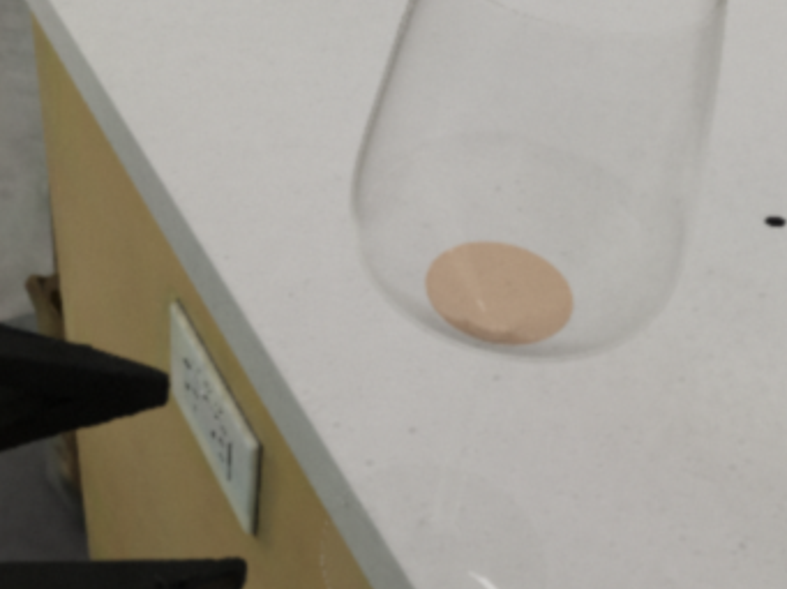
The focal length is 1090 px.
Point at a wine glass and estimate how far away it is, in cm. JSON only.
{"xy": [536, 95], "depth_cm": 21.6}
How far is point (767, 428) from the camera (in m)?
0.440
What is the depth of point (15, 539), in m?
1.390
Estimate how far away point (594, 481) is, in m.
0.410
